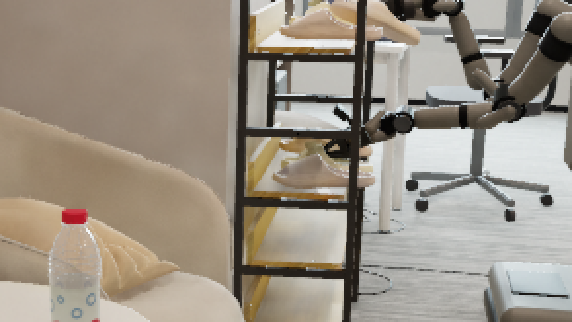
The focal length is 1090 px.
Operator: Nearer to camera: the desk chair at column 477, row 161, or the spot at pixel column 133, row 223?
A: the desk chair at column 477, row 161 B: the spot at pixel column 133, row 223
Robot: B
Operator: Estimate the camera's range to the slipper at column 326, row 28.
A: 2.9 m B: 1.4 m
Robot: A
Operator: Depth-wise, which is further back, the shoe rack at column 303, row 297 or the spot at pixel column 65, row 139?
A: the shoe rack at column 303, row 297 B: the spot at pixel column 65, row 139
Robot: A
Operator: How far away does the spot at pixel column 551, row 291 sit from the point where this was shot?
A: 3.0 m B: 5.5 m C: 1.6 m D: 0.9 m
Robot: A
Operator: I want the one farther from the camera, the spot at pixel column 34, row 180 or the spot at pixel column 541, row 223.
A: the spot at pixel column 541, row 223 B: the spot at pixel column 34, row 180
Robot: A
